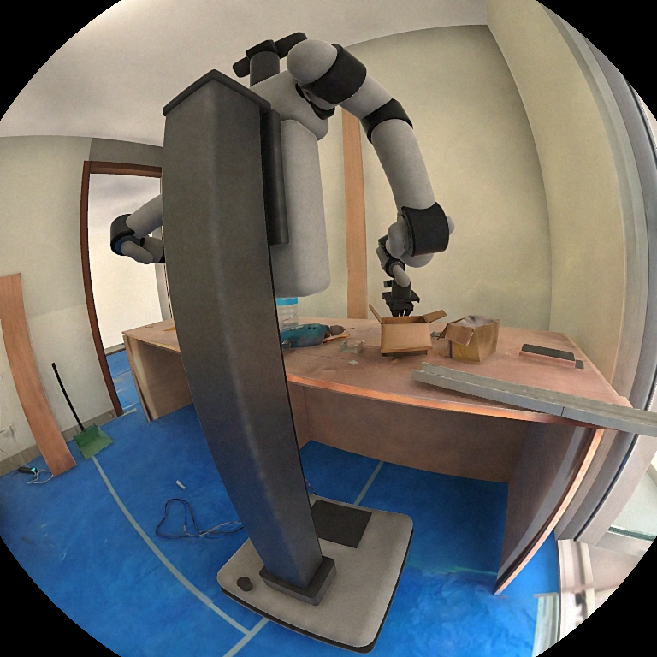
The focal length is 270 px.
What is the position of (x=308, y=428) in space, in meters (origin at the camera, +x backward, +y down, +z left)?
(-1.434, 0.561, 0.113)

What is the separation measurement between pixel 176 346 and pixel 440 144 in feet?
4.98

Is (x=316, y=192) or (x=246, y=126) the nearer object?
(x=246, y=126)

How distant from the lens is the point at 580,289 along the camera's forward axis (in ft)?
2.11

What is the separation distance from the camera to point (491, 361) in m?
0.56

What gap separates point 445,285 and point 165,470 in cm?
178.4

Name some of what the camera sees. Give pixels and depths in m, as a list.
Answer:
- open cardboard box (405,333): 0.619 m
- black topped slab (539,355): 0.513 m
- long silver metal channel (505,388): 0.410 m
- teal power drill (309,335): 0.807 m

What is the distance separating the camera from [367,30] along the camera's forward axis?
836mm

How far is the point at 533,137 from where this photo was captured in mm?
774

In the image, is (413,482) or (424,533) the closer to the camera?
(424,533)

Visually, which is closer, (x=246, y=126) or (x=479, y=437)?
(x=246, y=126)

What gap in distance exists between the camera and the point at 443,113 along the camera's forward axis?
0.94 metres

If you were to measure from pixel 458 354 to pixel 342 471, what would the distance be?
2.935ft

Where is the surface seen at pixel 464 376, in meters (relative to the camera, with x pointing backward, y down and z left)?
(-0.464, 0.093, -0.262)

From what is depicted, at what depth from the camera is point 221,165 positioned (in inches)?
9.61

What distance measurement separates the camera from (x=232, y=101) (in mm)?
236

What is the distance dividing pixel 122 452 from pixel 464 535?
6.344 feet

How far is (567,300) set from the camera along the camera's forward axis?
2.507 feet
